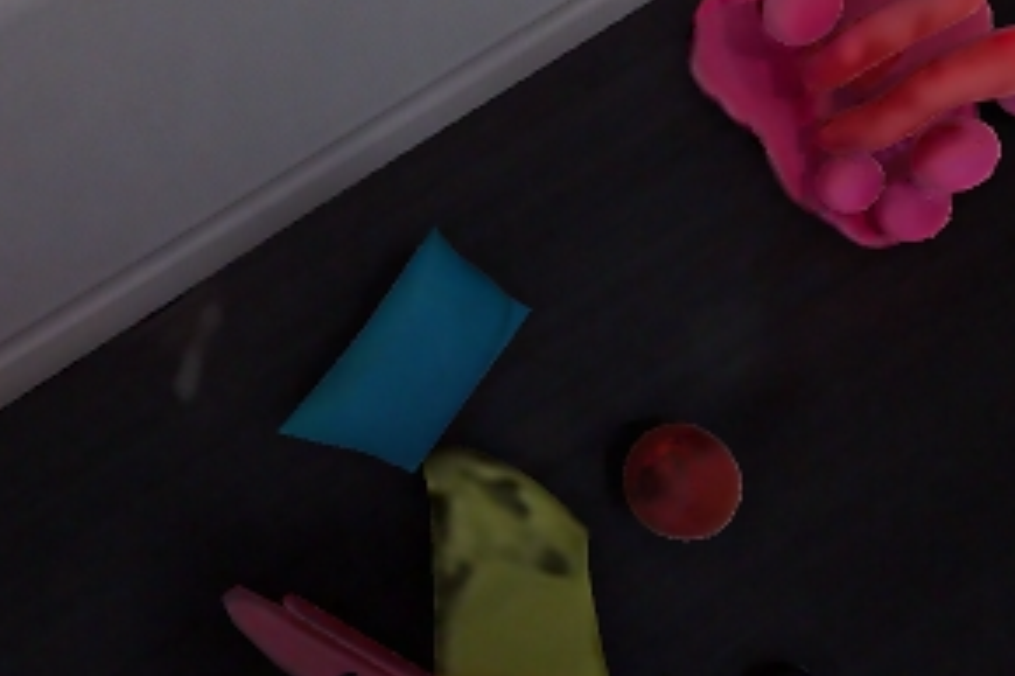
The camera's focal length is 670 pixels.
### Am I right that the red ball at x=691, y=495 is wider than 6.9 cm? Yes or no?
no

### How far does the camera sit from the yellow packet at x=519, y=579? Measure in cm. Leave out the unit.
18.7

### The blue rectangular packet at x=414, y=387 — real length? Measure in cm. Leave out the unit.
5.9

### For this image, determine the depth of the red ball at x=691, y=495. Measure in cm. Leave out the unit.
18.2

